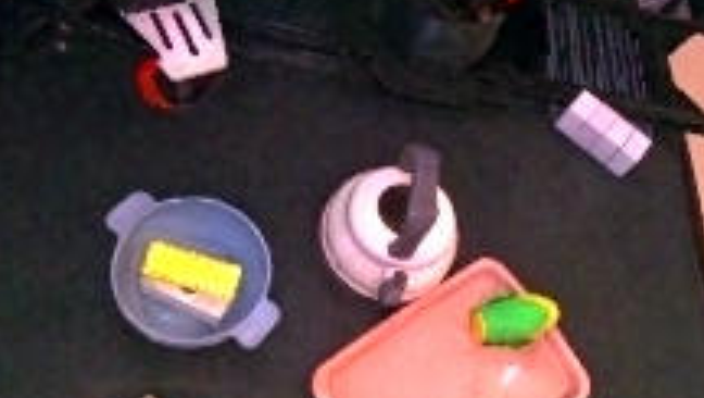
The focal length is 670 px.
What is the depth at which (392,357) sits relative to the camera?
1.907ft

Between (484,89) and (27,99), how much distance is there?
1.470ft

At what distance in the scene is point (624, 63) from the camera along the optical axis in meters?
0.820

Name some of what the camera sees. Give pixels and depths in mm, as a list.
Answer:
- kettle [409, 236]: 521 mm
- blue pot [236, 229]: 570 mm

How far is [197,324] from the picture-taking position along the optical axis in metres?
0.555

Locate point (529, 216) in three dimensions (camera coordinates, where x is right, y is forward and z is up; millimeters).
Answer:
(180, 683, -17)

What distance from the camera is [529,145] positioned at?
72.6 centimetres

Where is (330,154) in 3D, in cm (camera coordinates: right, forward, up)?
(-2.1, 66.2, 4.5)

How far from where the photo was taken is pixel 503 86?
719mm

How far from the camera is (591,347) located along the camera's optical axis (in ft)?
2.076

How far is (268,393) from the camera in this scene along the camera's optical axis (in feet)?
1.795

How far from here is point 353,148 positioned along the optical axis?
0.671 m
